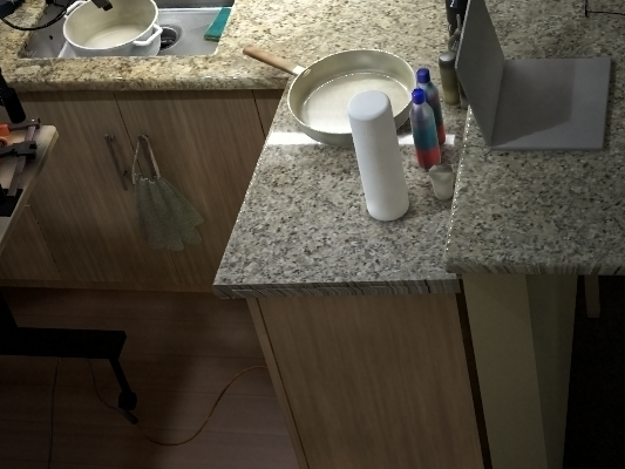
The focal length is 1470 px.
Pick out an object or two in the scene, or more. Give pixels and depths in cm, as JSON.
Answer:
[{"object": "bottle", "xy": [422, 133], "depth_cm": 300.9}, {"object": "cup", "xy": [445, 178], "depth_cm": 295.7}, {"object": "clamp", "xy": [24, 151], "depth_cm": 326.7}, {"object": "laptop", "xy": [508, 110], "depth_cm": 296.7}, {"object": "hanging cloth", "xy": [158, 210], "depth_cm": 372.6}]

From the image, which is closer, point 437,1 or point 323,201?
point 323,201

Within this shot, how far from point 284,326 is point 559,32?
859 millimetres

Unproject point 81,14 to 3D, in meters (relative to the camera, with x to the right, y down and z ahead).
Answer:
(-0.606, -0.576, 3.842)

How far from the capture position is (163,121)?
3608 millimetres

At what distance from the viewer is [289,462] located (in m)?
3.689

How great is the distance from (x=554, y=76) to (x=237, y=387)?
133.8cm

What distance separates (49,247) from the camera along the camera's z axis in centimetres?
405.1

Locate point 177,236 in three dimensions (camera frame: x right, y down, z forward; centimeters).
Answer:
(-34.8, 0.5, 378.1)

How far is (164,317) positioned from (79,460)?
50.8cm

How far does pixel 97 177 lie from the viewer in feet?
12.480

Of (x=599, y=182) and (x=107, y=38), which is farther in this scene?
(x=107, y=38)

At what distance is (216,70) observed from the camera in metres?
3.452

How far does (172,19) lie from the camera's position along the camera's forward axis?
3911 millimetres

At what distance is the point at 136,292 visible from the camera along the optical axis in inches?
165.89

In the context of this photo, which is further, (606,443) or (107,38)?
(107,38)

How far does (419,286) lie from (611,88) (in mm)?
571

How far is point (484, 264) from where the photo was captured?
270.5cm
